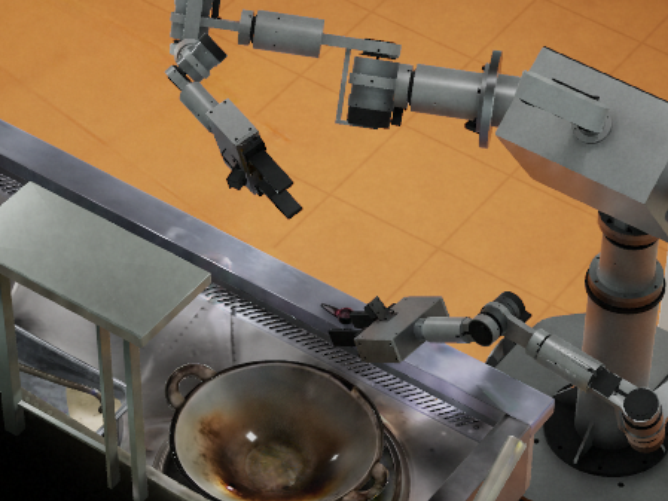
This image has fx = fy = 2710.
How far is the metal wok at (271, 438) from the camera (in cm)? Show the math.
Actual size ≈ 34.4 cm
Opposite edges: (169, 443), (385, 434)
Size in pixels = √((385 - 169)² + (443 - 434)²) = 216 px
Distance = focal length × actual size / size in pixels = 2710 × 34.4 / 216 = 431.6 cm
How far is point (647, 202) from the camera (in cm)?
435.3
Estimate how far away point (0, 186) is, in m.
4.890
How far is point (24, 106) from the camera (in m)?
6.167
